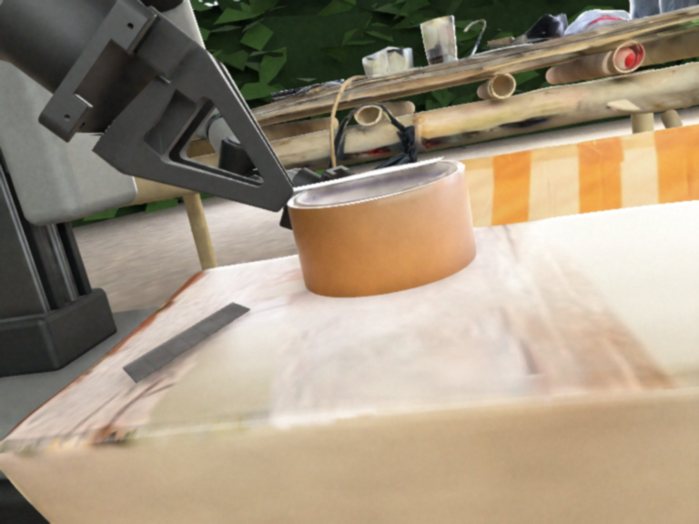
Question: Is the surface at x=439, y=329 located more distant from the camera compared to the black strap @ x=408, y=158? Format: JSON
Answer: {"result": false}

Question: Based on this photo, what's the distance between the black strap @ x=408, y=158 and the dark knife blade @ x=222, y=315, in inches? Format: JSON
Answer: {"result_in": 37.4}

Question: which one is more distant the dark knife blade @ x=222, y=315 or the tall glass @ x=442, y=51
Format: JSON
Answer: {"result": "tall glass"}

